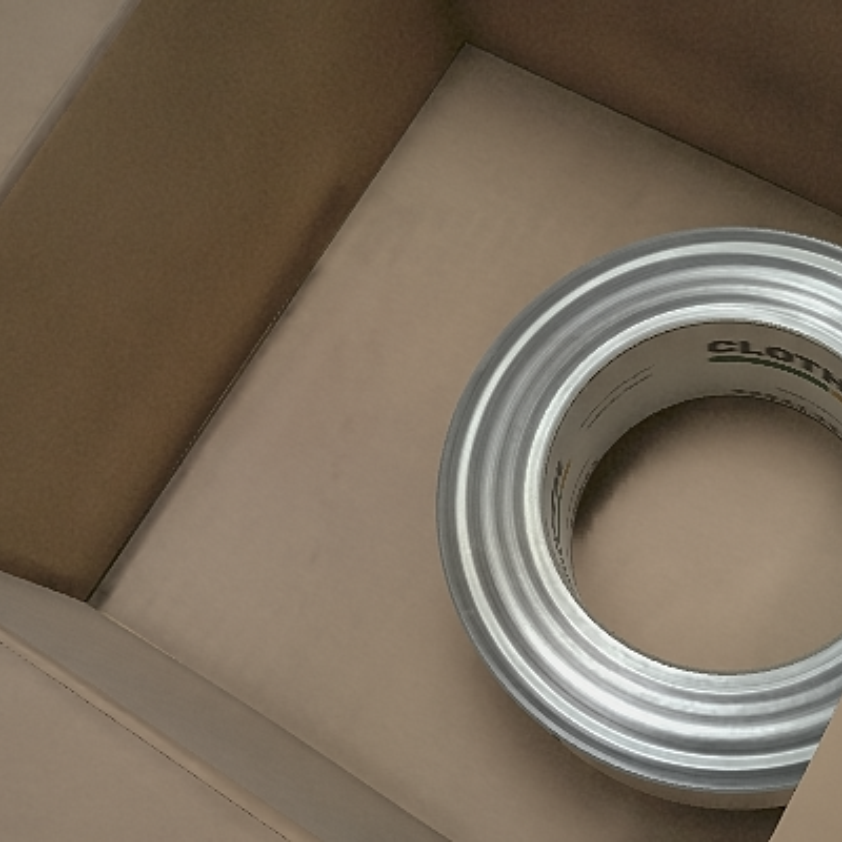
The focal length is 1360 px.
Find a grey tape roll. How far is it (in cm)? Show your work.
Pixel: (676, 310)
Edge pixels: (560, 742), (796, 234)
Apparent size = sqrt((796 - 560)**2 + (742 - 234)**2) = 560 px
Physical size ~ 13.4 cm
Distance = focal length * physical size / apparent size = 1360 * 13.4 / 560 = 32.5 cm
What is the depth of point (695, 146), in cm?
40.3
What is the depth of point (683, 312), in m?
0.33
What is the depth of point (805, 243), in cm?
33.1
